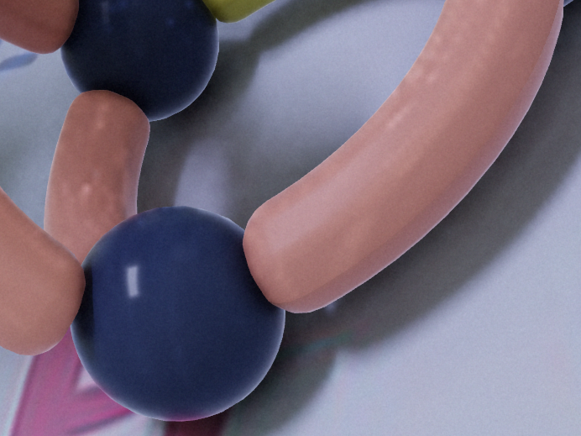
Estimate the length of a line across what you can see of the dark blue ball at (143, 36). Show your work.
Real size ≈ 3.2 cm
Endpoints: (78, 10), (215, 66)
Size in the image = √((215 − 78)² + (66 − 10)²) = 148 px
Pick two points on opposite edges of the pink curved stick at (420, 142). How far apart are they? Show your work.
Real size ≈ 1.9 cm
Endpoints: (379, 106), (473, 187)
Size in the image = √((473 − 379)² + (187 − 106)²) = 124 px
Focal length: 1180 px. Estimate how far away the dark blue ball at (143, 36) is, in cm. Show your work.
Distance = focal length × real size ÷ size in the image = 1180 × 3.2 ÷ 148 = 25.5 cm
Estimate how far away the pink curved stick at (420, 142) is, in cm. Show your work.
Distance = focal length × real size ÷ size in the image = 1180 × 1.9 ÷ 124 = 18.1 cm
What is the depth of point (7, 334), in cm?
18.1
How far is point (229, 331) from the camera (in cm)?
18.0
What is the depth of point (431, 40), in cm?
18.5
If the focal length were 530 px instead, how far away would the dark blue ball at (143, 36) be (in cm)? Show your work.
Distance = focal length × real size ÷ size in the image = 530 × 3.2 ÷ 148 = 11.5 cm
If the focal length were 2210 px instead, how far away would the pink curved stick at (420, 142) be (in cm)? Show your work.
Distance = focal length × real size ÷ size in the image = 2210 × 1.9 ÷ 124 = 33.9 cm
